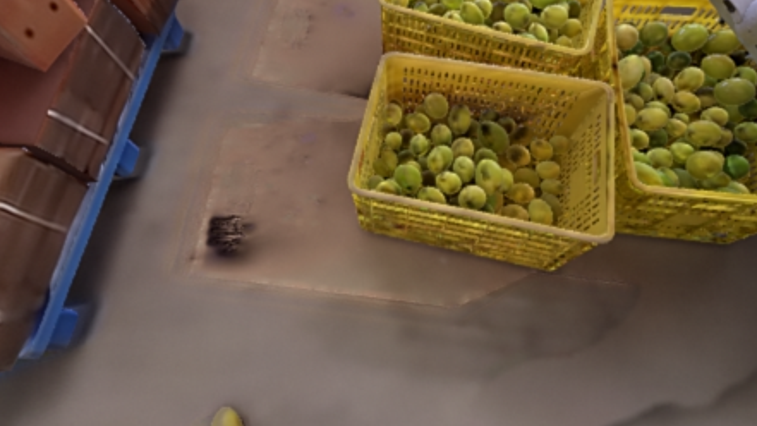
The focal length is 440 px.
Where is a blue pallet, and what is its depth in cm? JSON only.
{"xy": [62, 322], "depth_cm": 100.0}
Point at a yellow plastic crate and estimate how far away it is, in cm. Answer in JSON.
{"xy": [508, 248], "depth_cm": 94.1}
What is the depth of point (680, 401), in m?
0.877
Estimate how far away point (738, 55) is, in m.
0.976
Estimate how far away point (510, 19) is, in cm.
103.8
